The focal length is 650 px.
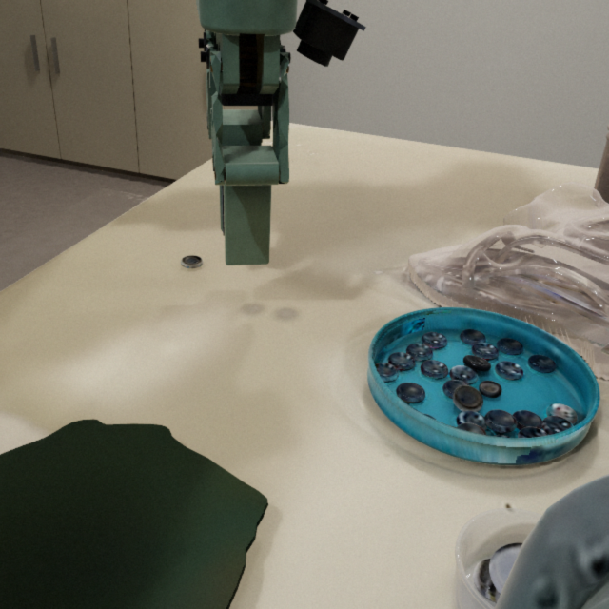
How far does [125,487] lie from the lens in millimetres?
226

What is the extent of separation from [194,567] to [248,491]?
34 millimetres

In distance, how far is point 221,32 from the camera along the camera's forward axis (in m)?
0.26

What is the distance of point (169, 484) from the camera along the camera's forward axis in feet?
0.75

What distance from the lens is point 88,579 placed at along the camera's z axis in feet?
0.65

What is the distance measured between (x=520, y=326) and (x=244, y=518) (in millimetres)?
185

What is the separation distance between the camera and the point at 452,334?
1.126 feet

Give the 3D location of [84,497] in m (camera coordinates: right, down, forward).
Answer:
(-0.074, 0.065, 0.221)

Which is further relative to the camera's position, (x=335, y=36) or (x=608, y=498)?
(x=335, y=36)

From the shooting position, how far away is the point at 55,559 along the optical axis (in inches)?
7.96

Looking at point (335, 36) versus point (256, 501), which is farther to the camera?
point (335, 36)

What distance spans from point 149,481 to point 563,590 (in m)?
0.15

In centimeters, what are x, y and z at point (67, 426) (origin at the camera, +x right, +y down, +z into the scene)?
(-9.2, 4.7, 25.3)

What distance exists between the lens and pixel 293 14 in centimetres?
26.8

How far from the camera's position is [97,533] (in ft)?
0.69

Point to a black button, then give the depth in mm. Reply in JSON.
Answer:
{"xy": [468, 398], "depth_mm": 289}

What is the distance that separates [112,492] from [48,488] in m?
0.02

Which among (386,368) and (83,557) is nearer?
(83,557)
